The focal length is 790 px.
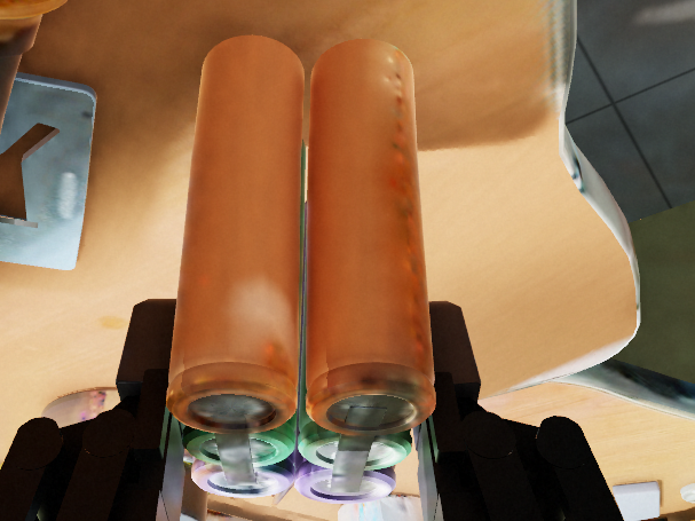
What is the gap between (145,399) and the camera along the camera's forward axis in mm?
111

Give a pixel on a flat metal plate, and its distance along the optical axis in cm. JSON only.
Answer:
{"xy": [44, 171], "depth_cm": 18.7}

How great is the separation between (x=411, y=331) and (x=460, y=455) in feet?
0.063

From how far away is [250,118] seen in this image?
122 mm

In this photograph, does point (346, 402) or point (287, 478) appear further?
point (287, 478)

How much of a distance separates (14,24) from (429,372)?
88mm

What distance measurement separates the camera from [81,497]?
9.9cm

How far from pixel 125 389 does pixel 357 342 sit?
38 millimetres

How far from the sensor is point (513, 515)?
4.00 inches

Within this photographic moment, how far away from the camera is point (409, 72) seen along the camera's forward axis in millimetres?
136

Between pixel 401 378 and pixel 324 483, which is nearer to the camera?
pixel 401 378

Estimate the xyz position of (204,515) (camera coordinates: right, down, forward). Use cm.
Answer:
(-5.7, 10.2, 30.7)

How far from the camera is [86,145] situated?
0.593 ft

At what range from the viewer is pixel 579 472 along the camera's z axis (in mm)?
107

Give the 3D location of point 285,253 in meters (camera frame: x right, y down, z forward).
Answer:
(-0.009, -0.001, 0.113)

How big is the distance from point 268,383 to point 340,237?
2.4cm

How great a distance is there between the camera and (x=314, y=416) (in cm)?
10.7
